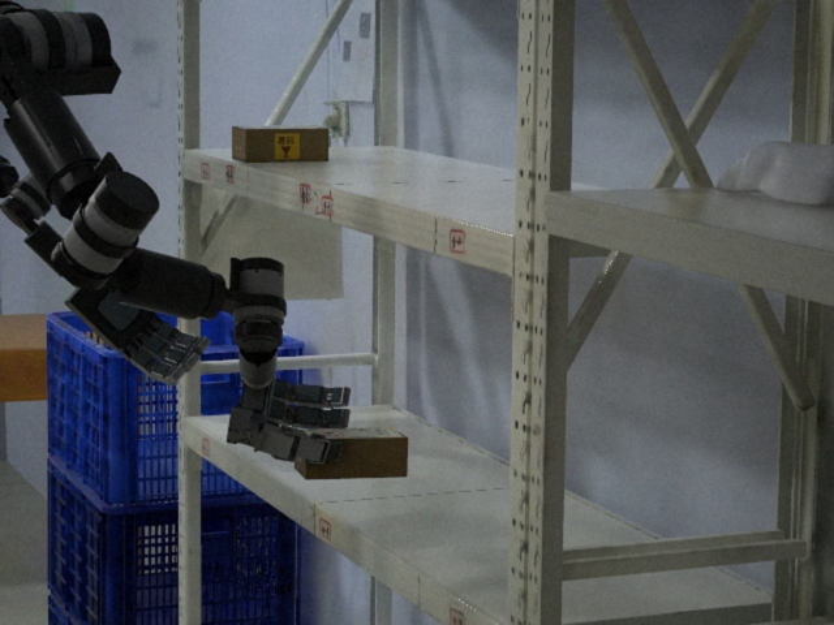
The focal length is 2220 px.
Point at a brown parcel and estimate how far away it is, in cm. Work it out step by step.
Location: (258, 143)
Endpoints: (231, 143), (328, 143)
Span in the image = 328 - 231 = 97 px
True span: about 16.0 cm
Depth = focal length * true span / span in the image = 2220 * 16.0 / 97 = 366.2 cm
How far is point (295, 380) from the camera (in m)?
4.63
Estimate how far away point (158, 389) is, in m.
4.51
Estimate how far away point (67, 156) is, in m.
2.67
